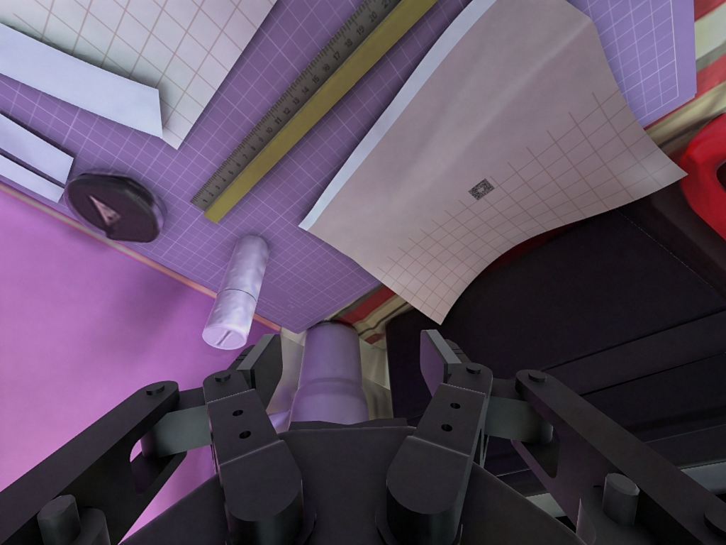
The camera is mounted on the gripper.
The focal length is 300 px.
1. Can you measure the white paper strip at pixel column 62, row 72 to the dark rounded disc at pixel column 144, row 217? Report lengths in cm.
10.2 cm
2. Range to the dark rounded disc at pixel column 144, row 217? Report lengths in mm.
251 mm
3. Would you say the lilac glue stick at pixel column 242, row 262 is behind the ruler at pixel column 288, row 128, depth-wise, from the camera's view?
yes
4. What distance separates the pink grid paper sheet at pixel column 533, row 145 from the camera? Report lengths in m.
0.228 m
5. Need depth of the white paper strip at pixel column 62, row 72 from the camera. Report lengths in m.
0.185 m
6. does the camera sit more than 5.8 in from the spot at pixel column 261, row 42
yes
